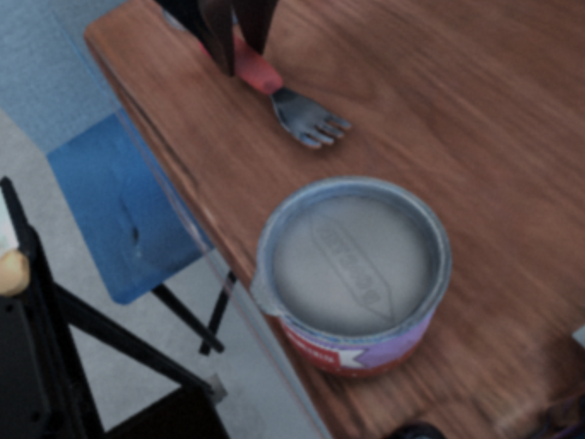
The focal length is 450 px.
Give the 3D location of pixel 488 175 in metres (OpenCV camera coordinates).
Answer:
(0.091, -0.020, 0.243)

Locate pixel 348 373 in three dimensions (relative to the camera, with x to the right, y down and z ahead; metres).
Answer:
(0.020, 0.065, 0.192)

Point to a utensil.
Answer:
(303, 113)

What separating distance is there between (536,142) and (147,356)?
1.619 feet

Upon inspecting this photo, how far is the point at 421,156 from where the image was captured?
253mm

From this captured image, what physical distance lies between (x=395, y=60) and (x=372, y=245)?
0.515ft

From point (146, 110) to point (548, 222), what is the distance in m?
0.238

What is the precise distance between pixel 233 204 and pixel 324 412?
118 millimetres

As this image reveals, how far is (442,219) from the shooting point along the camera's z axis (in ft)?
0.765

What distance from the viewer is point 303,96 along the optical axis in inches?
10.84

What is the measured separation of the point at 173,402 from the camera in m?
0.740

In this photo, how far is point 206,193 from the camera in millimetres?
257

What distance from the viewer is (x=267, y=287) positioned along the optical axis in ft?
0.535

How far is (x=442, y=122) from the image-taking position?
26.3cm

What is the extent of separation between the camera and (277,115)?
0.884ft
